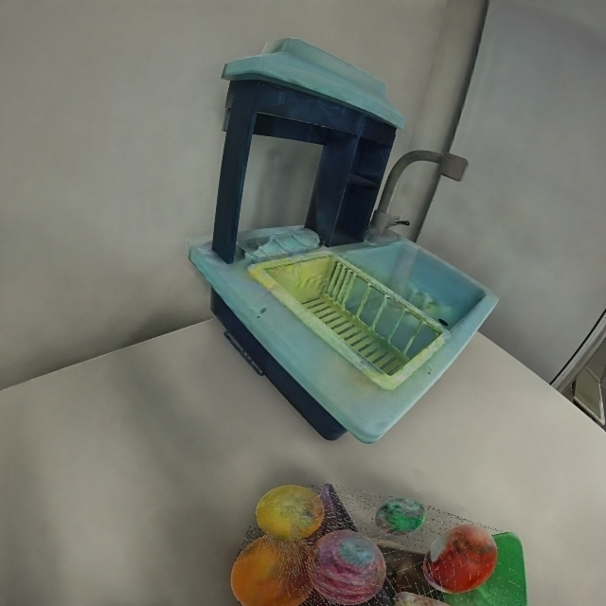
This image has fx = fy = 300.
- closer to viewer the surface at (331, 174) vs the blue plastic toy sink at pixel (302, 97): blue plastic toy sink at pixel (302, 97)
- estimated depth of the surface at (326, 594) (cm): 10
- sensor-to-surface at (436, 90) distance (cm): 49
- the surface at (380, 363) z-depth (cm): 31
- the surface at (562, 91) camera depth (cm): 30
